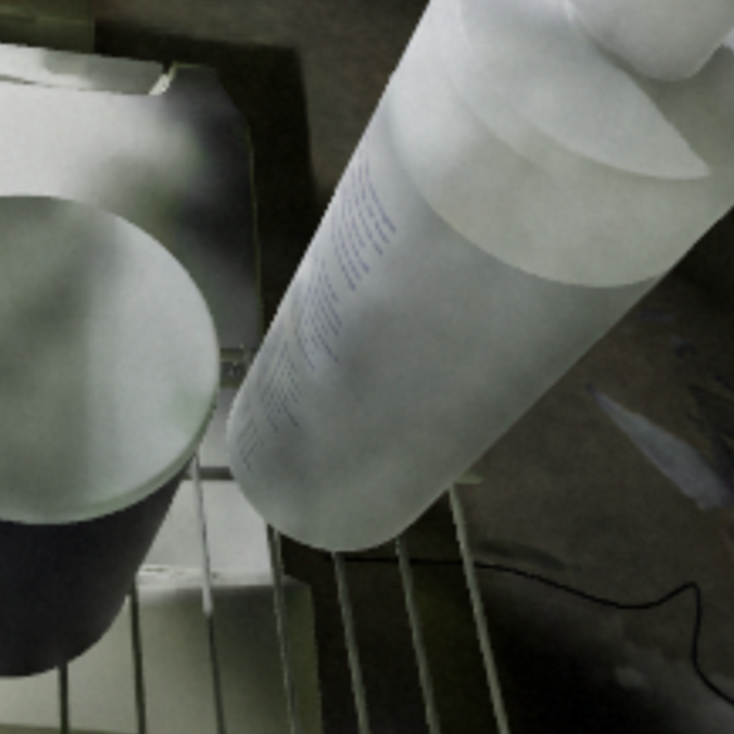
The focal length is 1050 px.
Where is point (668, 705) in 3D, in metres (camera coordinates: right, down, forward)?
(0.492, 0.566, 1.813)

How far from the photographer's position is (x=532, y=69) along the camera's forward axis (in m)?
0.221

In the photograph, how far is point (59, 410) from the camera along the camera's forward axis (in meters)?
0.221

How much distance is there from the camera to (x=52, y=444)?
0.217 metres

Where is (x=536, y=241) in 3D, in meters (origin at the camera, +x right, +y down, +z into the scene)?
(0.034, -0.026, 0.232)

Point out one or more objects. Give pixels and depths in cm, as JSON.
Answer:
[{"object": "tall white bottle", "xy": [627, 153], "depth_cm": 21.9}]

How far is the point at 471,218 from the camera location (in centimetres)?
23.5

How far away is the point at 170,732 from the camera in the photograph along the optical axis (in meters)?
0.509

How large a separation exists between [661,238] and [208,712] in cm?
38.6

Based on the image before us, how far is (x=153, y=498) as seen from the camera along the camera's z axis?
0.752 feet

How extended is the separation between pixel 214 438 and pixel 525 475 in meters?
1.299

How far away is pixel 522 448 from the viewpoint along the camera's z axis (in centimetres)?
199.5

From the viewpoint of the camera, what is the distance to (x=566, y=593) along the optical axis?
6.106 feet

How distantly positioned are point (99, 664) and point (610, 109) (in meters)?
0.380
